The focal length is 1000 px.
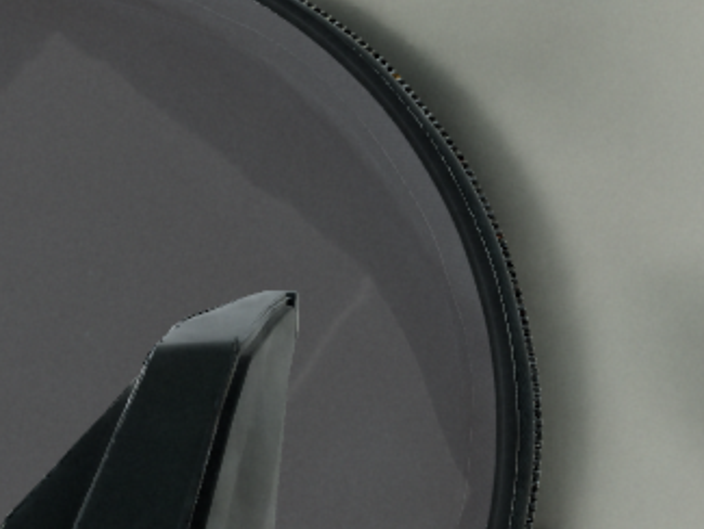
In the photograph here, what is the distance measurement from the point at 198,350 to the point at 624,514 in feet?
0.40

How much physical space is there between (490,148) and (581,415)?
5.3cm

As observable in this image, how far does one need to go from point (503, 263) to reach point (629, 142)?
0.04 meters

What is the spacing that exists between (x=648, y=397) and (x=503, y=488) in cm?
3.9

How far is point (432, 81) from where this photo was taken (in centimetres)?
19.3

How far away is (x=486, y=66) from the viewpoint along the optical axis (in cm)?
19.3

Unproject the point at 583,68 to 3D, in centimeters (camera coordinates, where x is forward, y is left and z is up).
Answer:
(19.1, -4.5, 3.8)

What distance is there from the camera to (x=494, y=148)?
0.19 m

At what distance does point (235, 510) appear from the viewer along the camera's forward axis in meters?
0.07

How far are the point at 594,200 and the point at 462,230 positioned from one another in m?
0.04

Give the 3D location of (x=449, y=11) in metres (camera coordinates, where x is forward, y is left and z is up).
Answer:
(0.195, -0.019, 0.050)

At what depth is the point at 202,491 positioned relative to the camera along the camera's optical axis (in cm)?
6.5

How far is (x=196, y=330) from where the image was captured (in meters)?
0.09

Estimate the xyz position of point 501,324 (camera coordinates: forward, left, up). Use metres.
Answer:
(0.163, -0.025, -0.010)

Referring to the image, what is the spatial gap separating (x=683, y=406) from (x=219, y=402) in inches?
5.08

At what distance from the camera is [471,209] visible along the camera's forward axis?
0.17 m

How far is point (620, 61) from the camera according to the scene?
0.19 m

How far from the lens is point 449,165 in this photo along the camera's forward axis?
170mm
